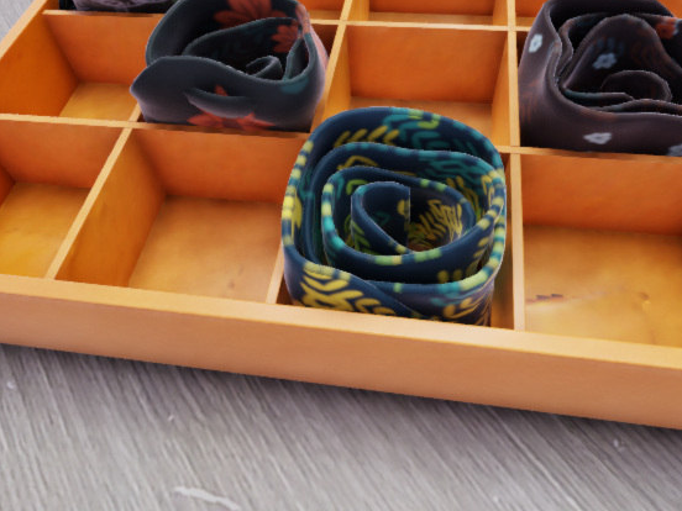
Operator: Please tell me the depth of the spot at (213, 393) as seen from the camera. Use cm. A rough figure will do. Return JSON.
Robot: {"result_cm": 22}
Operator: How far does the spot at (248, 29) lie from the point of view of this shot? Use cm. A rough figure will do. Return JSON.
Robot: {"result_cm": 25}
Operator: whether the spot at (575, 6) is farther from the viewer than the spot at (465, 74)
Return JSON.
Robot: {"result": false}
